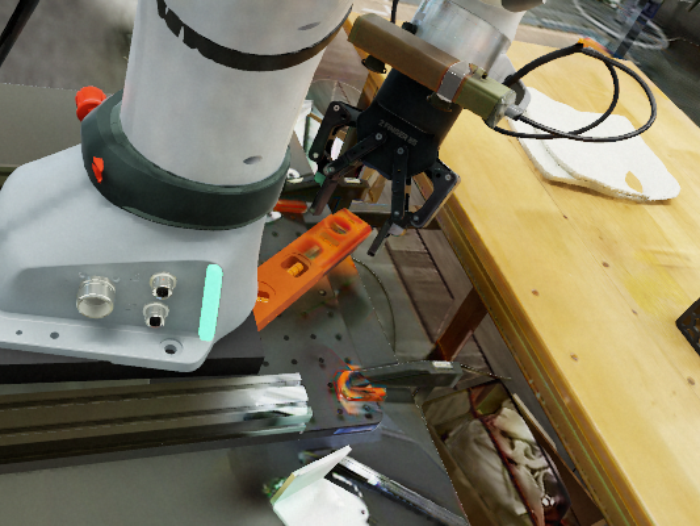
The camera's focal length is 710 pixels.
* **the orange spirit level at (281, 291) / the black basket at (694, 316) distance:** 43.9 centimeters
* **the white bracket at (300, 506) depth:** 51.0 centimeters
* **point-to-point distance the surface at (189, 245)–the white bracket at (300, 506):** 20.6 centimeters
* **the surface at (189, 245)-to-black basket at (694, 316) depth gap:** 29.3 centimeters
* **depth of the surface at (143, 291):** 47.2 centimeters
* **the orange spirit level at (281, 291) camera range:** 61.9 centimeters
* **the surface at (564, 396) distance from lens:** 65.4 centimeters
